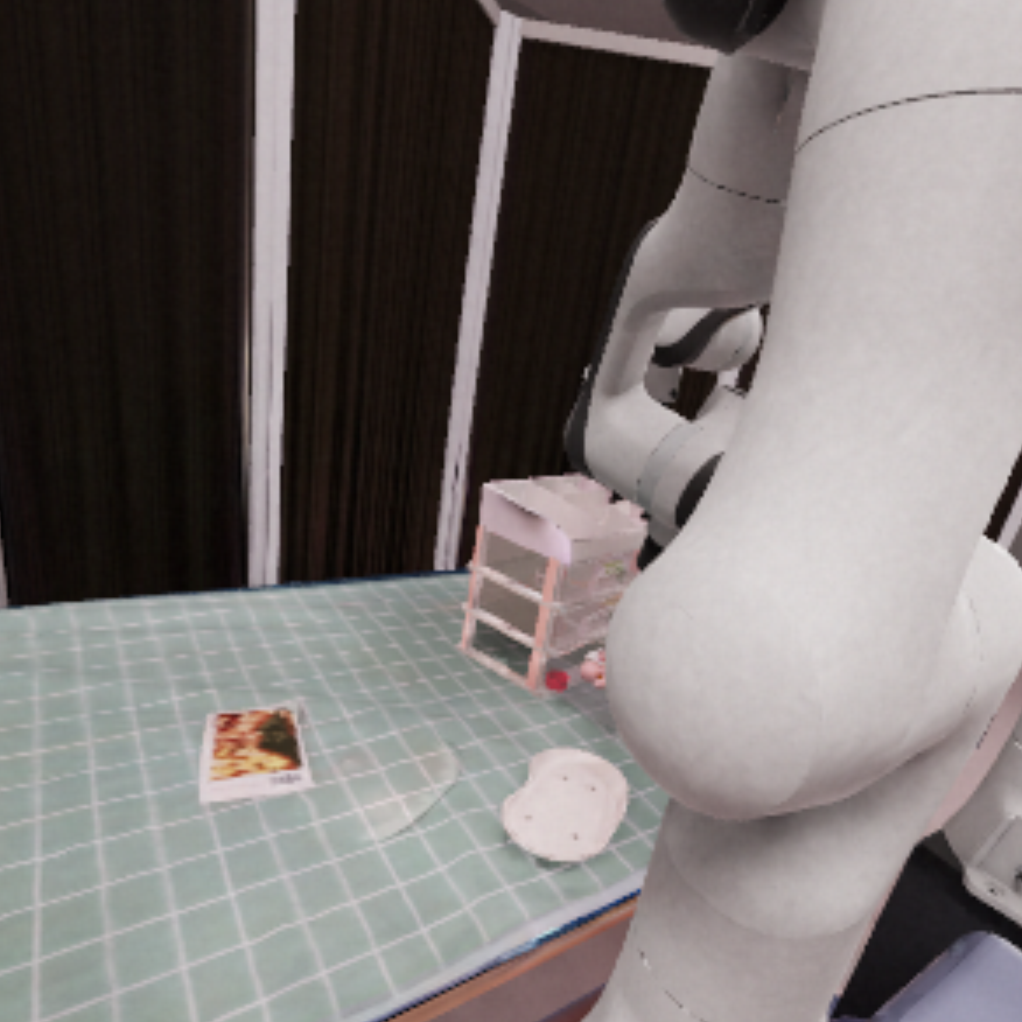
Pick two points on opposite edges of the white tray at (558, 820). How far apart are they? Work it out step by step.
Physical size: about 10.5 cm
Edges: (525, 780), (612, 833)
Size in pixels = sqrt((612 - 525)^2 + (833 - 780)^2) = 102 px
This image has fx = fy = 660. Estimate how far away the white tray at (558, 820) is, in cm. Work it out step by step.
Distance from the camera = focal length * physical size / size in pixels = 660 * 10.5 / 102 = 67.9 cm
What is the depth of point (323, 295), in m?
1.008
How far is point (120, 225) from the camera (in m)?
0.891
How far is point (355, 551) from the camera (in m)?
1.319
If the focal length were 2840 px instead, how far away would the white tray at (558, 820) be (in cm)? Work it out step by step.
Distance from the camera = focal length * physical size / size in pixels = 2840 * 10.5 / 102 = 292.4 cm
